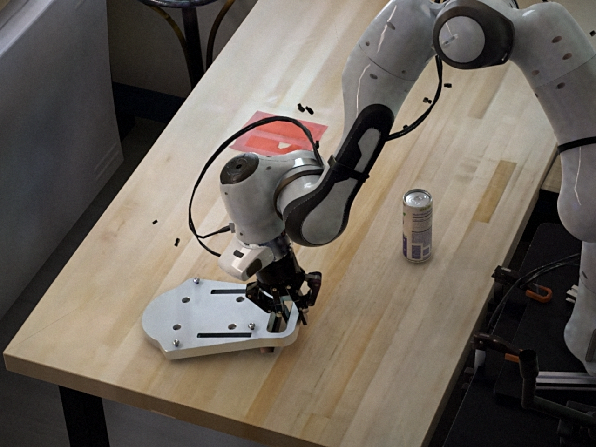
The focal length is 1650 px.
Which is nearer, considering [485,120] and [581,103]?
[581,103]

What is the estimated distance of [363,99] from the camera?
8.223 ft

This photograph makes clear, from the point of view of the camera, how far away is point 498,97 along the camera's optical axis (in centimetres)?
334.4

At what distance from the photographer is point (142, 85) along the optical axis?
447.9 cm

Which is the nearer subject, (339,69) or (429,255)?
(429,255)

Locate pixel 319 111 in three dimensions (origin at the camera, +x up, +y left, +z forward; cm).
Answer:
(22.5, -4.4, 333.1)

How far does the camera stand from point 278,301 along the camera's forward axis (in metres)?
2.778

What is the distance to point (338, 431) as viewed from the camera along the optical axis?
2.687 metres

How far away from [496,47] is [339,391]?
682 mm

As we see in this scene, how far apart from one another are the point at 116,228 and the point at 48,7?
0.905m

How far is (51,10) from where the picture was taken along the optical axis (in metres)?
3.816

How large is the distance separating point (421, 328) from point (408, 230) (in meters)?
0.189

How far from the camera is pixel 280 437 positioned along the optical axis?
2.698 meters

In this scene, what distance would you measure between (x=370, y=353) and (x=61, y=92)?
146.7 centimetres

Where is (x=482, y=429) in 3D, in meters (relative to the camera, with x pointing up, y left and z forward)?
(-0.331, -0.296, 2.651)

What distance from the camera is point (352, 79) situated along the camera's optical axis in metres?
2.521

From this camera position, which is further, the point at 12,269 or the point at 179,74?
the point at 179,74
